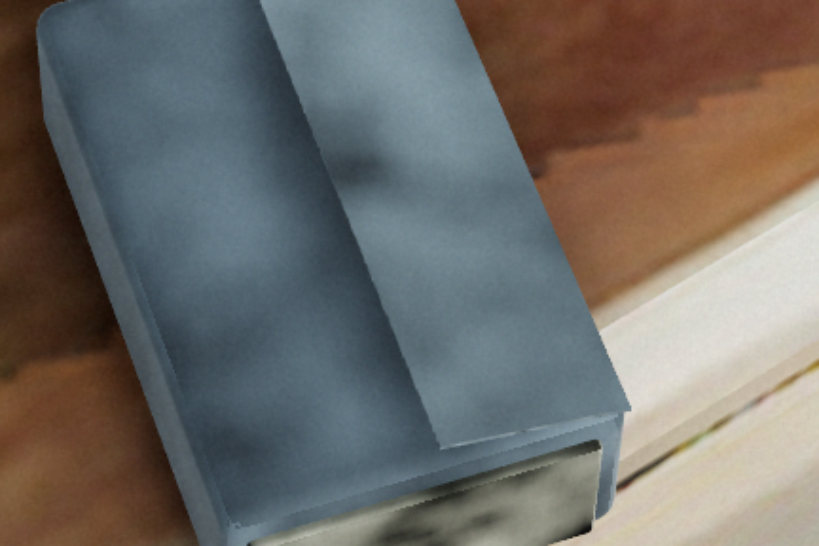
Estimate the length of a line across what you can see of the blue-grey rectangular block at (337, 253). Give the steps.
Physical size: about 5.5 cm
Opposite edges: (121, 333), (534, 182)
Size in the image = sqrt((534 - 121)^2 + (333 - 182)^2) = 440 px
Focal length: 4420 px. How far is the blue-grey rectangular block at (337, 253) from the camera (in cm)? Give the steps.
Depth = focal length * physical size / size in the image = 4420 * 5.5 / 440 = 55.2 cm
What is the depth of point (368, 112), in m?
0.554
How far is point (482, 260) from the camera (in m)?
0.544
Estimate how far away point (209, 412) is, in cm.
53.3
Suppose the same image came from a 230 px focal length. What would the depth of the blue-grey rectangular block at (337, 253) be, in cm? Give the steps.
Depth = focal length * physical size / size in the image = 230 * 5.5 / 440 = 2.9 cm
